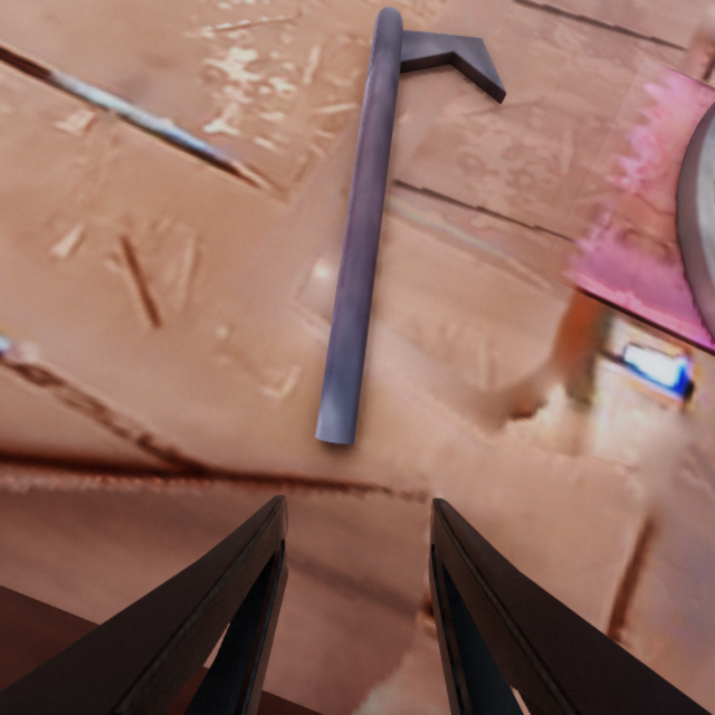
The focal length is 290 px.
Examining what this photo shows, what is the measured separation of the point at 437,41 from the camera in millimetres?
194

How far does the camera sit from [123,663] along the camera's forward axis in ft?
0.121

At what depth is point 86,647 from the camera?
3.9 cm

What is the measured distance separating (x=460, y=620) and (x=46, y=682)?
0.249 feet

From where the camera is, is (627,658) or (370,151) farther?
(370,151)

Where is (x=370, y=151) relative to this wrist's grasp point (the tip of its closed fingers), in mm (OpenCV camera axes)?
(8, -165, 72)

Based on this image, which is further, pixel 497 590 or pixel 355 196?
pixel 355 196

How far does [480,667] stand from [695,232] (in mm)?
249

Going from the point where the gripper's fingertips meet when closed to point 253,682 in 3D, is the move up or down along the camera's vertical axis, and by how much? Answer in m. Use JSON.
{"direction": "down", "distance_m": 0.021}

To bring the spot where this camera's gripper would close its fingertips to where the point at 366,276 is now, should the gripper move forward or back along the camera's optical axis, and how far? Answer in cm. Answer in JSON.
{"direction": "forward", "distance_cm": 6.1}

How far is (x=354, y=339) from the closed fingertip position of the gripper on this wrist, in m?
0.079

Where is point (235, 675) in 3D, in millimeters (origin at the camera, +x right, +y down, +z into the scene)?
(-27, 69, 64)

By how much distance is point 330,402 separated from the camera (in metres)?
0.139

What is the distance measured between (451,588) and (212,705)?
0.058 metres

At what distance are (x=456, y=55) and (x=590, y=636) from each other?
0.287 metres

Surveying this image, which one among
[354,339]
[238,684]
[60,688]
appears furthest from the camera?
[354,339]

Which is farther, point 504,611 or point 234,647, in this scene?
point 234,647

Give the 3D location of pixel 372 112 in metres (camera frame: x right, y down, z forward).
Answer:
(0.009, -0.142, 0.168)

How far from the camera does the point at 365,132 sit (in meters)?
0.167

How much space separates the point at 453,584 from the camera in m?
0.076

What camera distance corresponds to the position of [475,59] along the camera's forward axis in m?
0.192

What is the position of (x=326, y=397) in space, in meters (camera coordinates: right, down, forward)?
(-0.015, 0.019, 0.140)

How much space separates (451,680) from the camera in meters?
0.064

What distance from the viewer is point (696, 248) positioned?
0.171 m

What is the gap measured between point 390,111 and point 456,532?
21.3cm

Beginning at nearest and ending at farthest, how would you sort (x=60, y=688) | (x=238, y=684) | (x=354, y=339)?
(x=60, y=688) < (x=238, y=684) < (x=354, y=339)

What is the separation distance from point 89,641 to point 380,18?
0.295 m
